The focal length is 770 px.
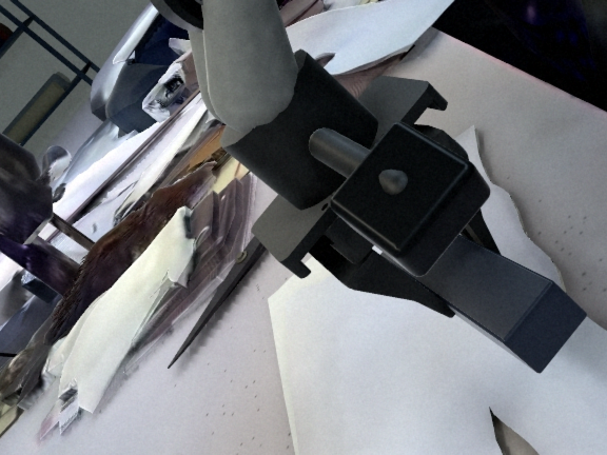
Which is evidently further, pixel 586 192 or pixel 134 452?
pixel 134 452

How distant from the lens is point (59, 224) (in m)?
1.202

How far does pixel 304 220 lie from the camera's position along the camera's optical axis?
339 millimetres

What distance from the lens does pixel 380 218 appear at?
10.38 inches

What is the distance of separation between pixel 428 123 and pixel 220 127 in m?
0.615

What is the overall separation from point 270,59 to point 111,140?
1.976 m

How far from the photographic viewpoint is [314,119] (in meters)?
0.321

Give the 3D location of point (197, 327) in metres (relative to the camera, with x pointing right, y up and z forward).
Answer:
(-0.109, -0.103, 0.795)

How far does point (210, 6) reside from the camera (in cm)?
29.4

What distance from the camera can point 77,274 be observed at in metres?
1.229

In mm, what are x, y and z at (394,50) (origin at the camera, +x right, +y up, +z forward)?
(105, 204, 875)

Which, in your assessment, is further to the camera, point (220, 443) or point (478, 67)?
point (478, 67)

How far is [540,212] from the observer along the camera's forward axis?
1.626 feet

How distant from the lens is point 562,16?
6.339 feet

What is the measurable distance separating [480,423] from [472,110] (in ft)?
1.100

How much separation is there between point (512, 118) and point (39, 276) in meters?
0.858

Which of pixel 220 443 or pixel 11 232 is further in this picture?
pixel 11 232

